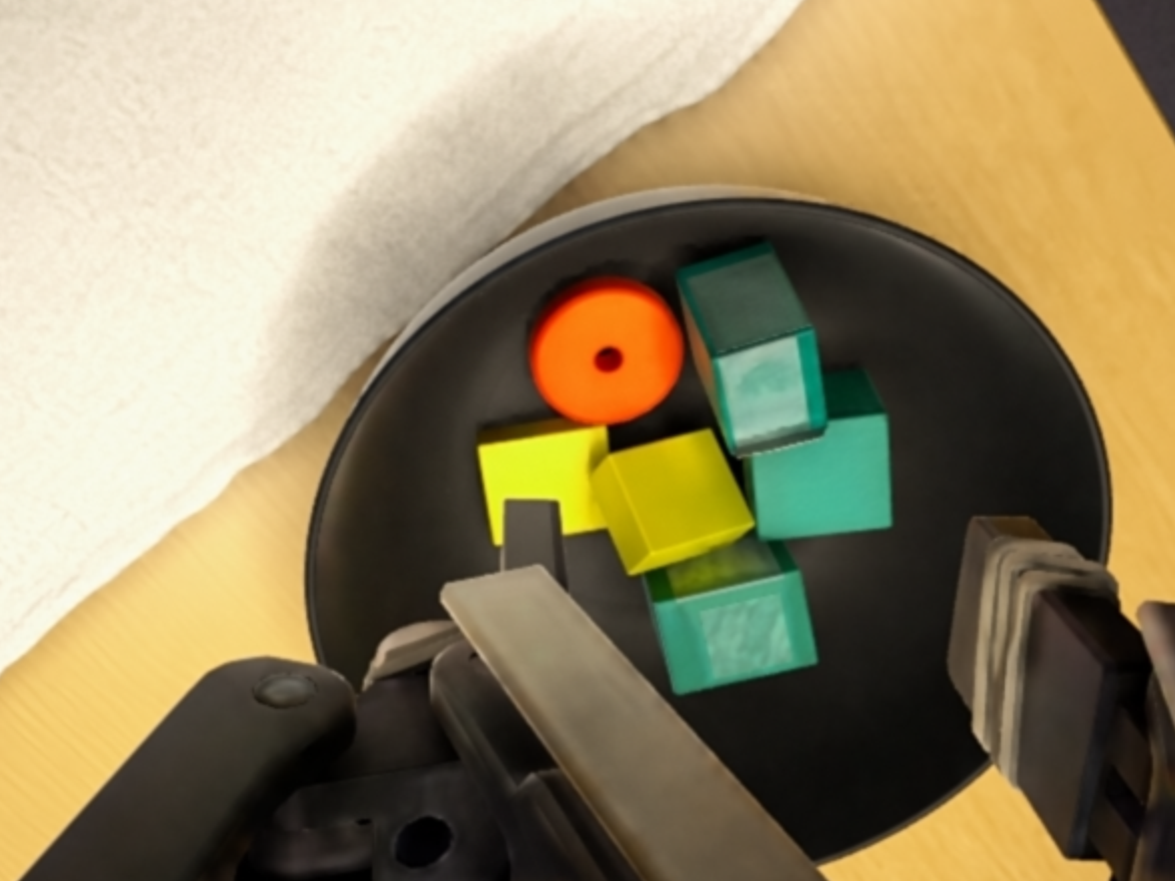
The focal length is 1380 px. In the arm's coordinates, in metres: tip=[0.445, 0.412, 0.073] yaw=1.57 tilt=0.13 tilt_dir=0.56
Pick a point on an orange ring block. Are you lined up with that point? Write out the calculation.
Orange ring block: at (567, 319)
Spot straight below the gripper: (597, 217)
Gap right in the picture: about -0.004 m
Gap up in the picture: about -0.027 m
Picture right, in the arm's axes = (cos(yaw), sin(yaw)) = (cos(1.57), sin(1.57)) = (0.001, 1.000)
Picture up, in the arm's axes = (-sin(yaw), cos(yaw)) = (-1.000, 0.001)
Move = gap right * picture right + gap up * picture up = -0.004 * (0.001, 1.000) + (-0.027) * (-1.000, 0.001) = (0.027, -0.004) m
New position = tip + move = (0.445, 0.412) + (0.027, -0.004) = (0.472, 0.408) m
Distance to move = sqrt(0.027^2 + (-0.004)^2) = 0.027 m
Lined up (within 0.02 m)? 0.027 >= 0.02, so no
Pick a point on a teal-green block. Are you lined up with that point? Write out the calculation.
Teal-green block: at (737, 355)
Spot straight below the gripper: (597, 217)
Gap right in the picture: about 0.029 m
Gap up in the picture: about -0.024 m
Picture right, in the arm's axes = (cos(yaw), sin(yaw)) = (cos(1.57), sin(1.57)) = (0.001, 1.000)
Picture up, in the arm's axes = (-sin(yaw), cos(yaw)) = (-1.000, 0.001)
Move = gap right * picture right + gap up * picture up = 0.029 * (0.001, 1.000) + (-0.024) * (-1.000, 0.001) = (0.024, 0.029) m
New position = tip + move = (0.445, 0.412) + (0.024, 0.029) = (0.469, 0.441) m
Distance to move = sqrt(0.024^2 + 0.029^2) = 0.038 m
Lined up (within 0.02 m)? 0.038 >= 0.02, so no
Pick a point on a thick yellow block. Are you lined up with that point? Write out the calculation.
Thick yellow block: at (681, 481)
Spot straight below the gripper: (597, 217)
Gap right in the picture: about 0.024 m
Gap up in the picture: about -0.064 m
Picture right, in the arm's axes = (cos(yaw), sin(yaw)) = (cos(1.57), sin(1.57)) = (0.001, 1.000)
Picture up, in the arm's axes = (-sin(yaw), cos(yaw)) = (-1.000, 0.001)
Move = gap right * picture right + gap up * picture up = 0.024 * (0.001, 1.000) + (-0.064) * (-1.000, 0.001) = (0.064, 0.024) m
New position = tip + move = (0.445, 0.412) + (0.064, 0.024) = (0.509, 0.436) m
Distance to move = sqrt(0.064^2 + 0.024^2) = 0.068 m
Lined up (within 0.02 m)? 0.068 >= 0.02, so no
